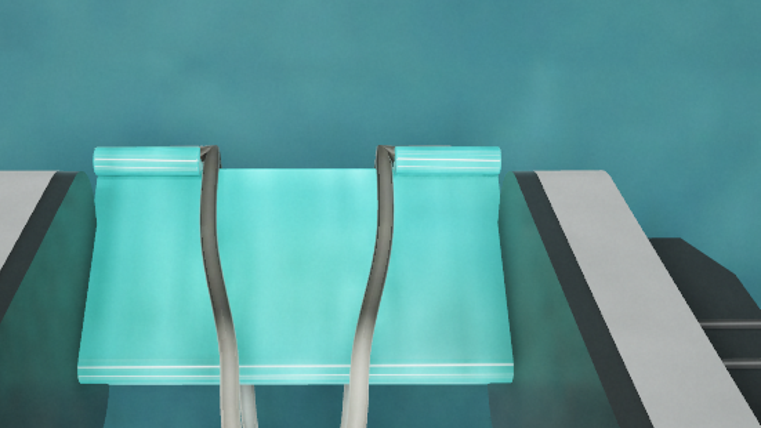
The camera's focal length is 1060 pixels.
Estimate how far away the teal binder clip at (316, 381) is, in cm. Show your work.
Physical span ~ 3.1 cm
Edge pixels: (78, 381), (512, 381)
Span in pixels = 512 - 78 = 434 px
Depth = focal length * physical span / span in pixels = 1060 * 3.1 / 434 = 7.6 cm
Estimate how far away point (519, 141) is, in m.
0.124
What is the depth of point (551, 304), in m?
0.063
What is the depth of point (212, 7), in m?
0.122
